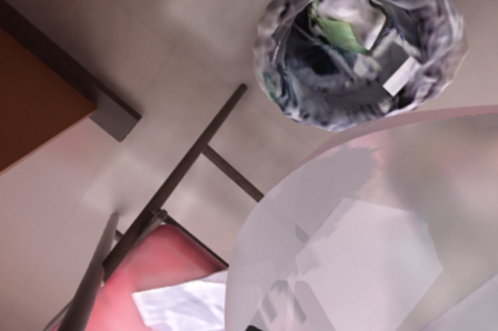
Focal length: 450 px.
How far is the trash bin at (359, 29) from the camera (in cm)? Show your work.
Actual span ~ 30.3 cm
Edge pixels: (254, 70), (460, 11)
Apparent span = sqrt((460 - 254)**2 + (70 - 11)**2) = 214 px
Distance from the camera = focal length * actual span / apparent span = 450 * 30.3 / 214 = 63.7 cm
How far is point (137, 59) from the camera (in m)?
0.92
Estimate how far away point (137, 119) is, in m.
0.94
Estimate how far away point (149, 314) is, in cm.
63.1
